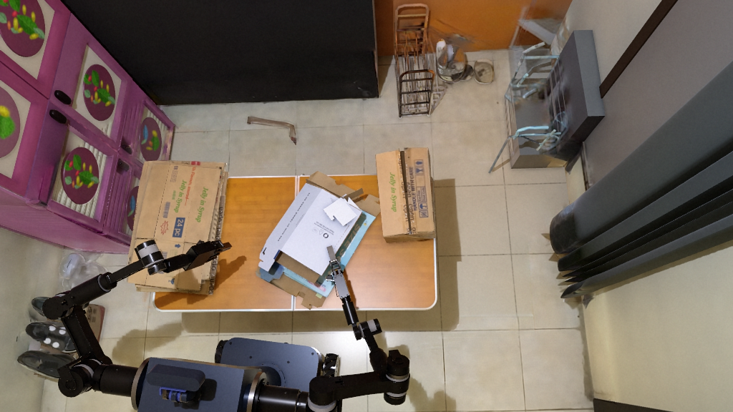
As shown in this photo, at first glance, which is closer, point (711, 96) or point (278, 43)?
point (711, 96)

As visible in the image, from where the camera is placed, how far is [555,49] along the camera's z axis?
3208mm

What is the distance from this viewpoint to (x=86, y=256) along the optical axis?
3.114 m

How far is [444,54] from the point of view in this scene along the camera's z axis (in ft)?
9.965

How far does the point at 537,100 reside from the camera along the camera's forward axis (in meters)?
3.020

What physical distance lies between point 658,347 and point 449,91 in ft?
6.032

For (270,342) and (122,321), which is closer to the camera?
(270,342)

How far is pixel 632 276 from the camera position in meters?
2.185

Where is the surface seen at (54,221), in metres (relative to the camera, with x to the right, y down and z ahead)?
(-1.355, 0.067, 2.353)

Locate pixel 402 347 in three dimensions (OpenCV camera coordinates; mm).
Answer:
(192, 753, 2877)

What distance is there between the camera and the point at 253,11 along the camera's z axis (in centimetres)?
249.3

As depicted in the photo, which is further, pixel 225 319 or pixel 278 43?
pixel 225 319

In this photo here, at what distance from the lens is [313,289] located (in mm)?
2272

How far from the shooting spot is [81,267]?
3027 mm

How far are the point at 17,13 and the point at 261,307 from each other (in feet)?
4.672

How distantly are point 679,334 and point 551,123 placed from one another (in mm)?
1406

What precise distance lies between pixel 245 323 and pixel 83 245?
96.3cm
